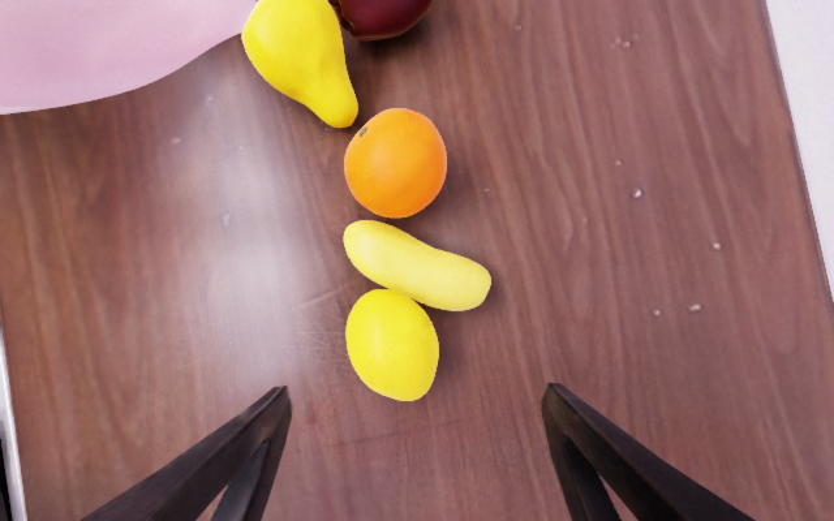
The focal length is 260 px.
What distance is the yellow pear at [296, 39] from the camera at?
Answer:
The camera depth at the yellow pear at [296, 39] is 16.5 centimetres.
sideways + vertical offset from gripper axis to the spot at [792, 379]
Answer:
The alignment correction needed for the spot at [792, 379] in the end effector's frame is 33.7 centimetres to the right and 11.2 centimetres down.
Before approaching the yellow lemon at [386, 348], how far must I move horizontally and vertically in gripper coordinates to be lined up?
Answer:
To line the gripper up with the yellow lemon at [386, 348] in its own frame, it should move 1.8 centimetres to the left and 3.1 centimetres down.
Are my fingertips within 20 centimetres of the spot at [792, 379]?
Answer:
No
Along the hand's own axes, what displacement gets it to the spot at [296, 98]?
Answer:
In the gripper frame, the offset from the fingertips to the spot at [296, 98] is 9.1 centimetres to the left, 11.1 centimetres up and 16.9 centimetres forward.
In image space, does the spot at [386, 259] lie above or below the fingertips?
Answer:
In the image, the spot at [386, 259] is above the fingertips.
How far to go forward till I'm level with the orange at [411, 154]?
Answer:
The gripper's remaining advance to be level with the orange at [411, 154] is 10.1 centimetres.
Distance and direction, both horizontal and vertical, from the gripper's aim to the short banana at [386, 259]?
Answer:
In the plane at right angles to the fingers, the tool must move to align with the short banana at [386, 259] by 2.0 centimetres to the left and 0.7 centimetres up.
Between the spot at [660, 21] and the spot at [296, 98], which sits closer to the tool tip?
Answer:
Of the spot at [660, 21] and the spot at [296, 98], the one closer to the gripper's fingertips is the spot at [296, 98].
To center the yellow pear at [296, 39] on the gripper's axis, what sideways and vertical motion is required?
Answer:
The in-plane displacement from the gripper axis to the yellow pear at [296, 39] amounts to 7.5 centimetres to the left and 14.0 centimetres up.
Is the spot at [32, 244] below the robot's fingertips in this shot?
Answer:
No.
